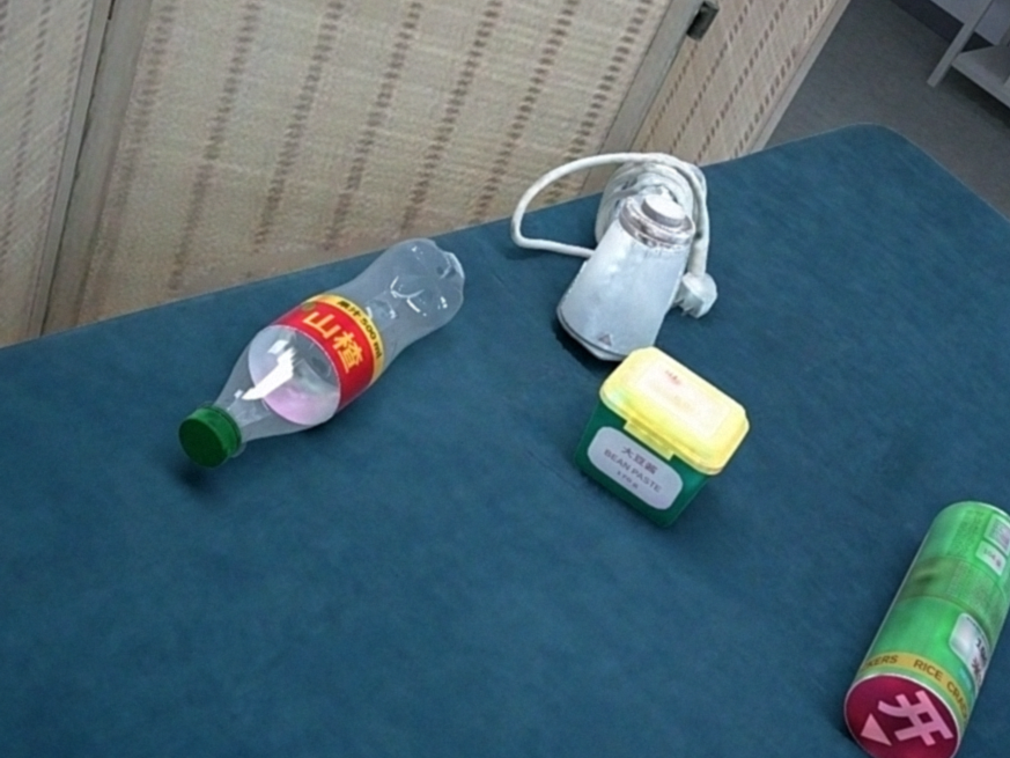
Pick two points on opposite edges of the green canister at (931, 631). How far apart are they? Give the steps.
True size: about 6.5 cm
Edge pixels: (886, 615), (992, 654)
Size in pixels = sqrt((992 - 886)^2 + (654 - 615)^2) = 113 px
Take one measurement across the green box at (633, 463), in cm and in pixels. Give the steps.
True size: about 7.7 cm
Edge pixels: (585, 430), (689, 502)
Size in pixels = sqrt((689 - 585)^2 + (502 - 430)^2) = 126 px
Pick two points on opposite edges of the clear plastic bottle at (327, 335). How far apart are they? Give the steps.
True size: about 6.1 cm
Edge pixels: (303, 303), (366, 387)
Size in pixels = sqrt((366 - 303)^2 + (387 - 303)^2) = 105 px
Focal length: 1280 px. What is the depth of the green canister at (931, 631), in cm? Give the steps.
Distance from the camera = focal length * true size / size in pixels = 1280 * 6.5 / 113 = 73.6 cm
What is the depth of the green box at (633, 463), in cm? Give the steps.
Distance from the camera = focal length * true size / size in pixels = 1280 * 7.7 / 126 = 78.2 cm
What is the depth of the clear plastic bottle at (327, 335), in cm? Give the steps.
Distance from the camera = focal length * true size / size in pixels = 1280 * 6.1 / 105 = 74.4 cm
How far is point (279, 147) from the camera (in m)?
1.162
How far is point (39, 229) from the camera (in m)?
1.112
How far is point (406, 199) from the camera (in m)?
1.231
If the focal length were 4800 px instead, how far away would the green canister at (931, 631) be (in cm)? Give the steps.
Distance from the camera = focal length * true size / size in pixels = 4800 * 6.5 / 113 = 276.1 cm
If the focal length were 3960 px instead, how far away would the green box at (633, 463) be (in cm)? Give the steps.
Distance from the camera = focal length * true size / size in pixels = 3960 * 7.7 / 126 = 242.0 cm
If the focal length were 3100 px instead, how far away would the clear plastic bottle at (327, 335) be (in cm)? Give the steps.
Distance from the camera = focal length * true size / size in pixels = 3100 * 6.1 / 105 = 180.1 cm
